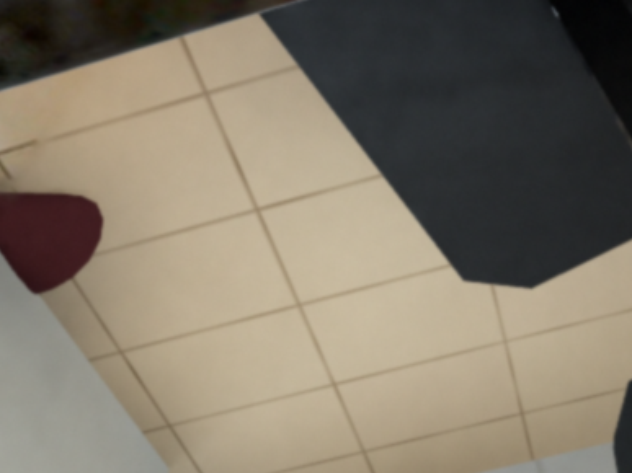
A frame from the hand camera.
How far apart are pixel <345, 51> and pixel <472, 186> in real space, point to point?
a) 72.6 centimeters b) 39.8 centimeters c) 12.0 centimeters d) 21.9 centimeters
d
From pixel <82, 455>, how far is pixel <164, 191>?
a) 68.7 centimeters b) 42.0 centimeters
b
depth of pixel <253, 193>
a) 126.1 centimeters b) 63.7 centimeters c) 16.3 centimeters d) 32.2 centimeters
a
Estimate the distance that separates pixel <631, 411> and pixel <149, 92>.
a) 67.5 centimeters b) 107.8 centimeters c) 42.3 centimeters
b
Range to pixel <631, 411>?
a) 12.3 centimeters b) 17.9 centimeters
a
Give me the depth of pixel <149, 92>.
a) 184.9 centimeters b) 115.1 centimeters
b
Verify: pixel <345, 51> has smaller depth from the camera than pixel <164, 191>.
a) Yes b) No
a
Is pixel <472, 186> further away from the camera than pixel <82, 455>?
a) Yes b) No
b
